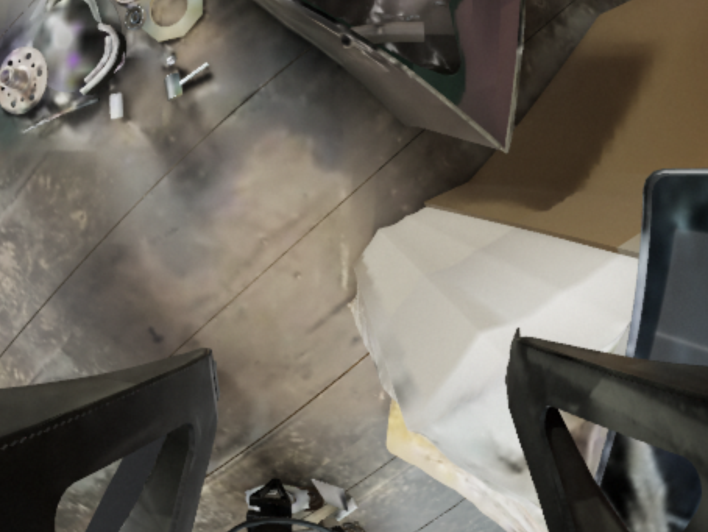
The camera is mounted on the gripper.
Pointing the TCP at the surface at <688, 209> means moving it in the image up.
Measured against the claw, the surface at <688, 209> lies right.
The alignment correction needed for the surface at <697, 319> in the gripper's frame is 13.1 cm right and 1.5 cm down.
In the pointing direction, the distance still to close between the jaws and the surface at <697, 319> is 3.6 cm.
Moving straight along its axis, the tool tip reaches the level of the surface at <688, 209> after 4.8 cm.
